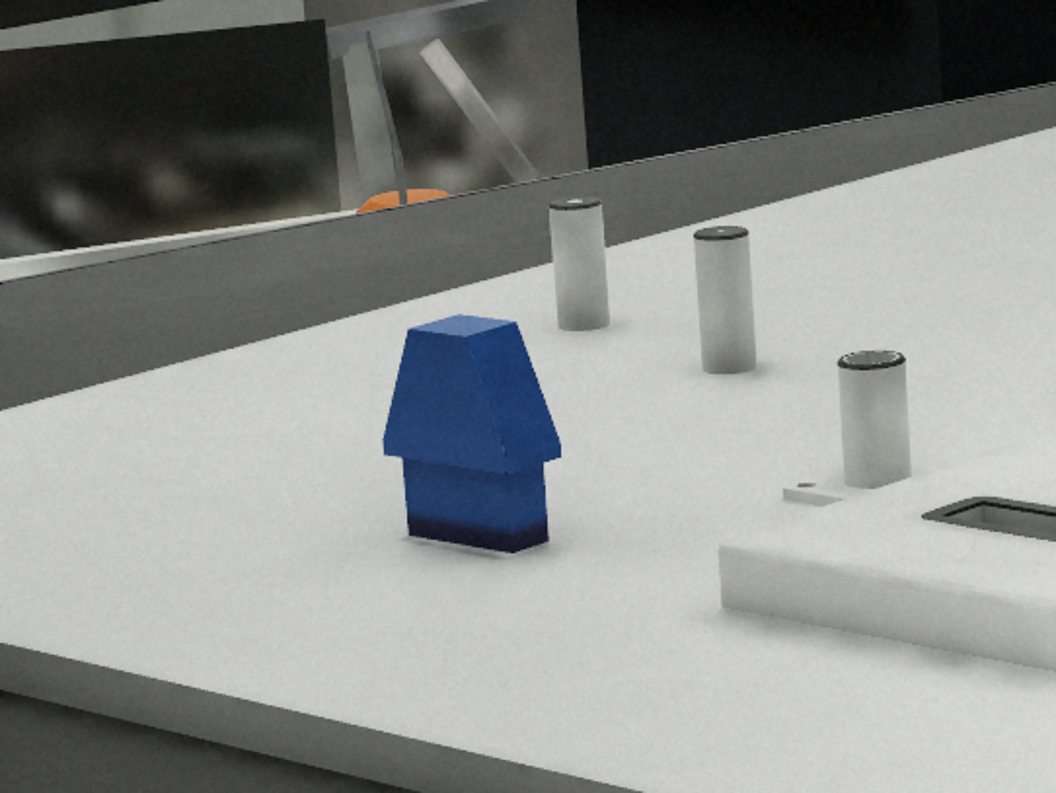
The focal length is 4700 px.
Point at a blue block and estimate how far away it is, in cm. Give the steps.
Location: (464, 415)
Opposite edges: (458, 543), (489, 318)
Size in pixels = sqrt((489 - 458)**2 + (543 - 318)**2) = 227 px
Actual size ~ 2.8 cm
Distance from the camera = focal length * actual size / size in pixels = 4700 * 2.8 / 227 = 58.0 cm
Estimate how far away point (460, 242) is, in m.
0.78
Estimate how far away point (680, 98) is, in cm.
112.3
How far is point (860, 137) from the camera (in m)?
0.85
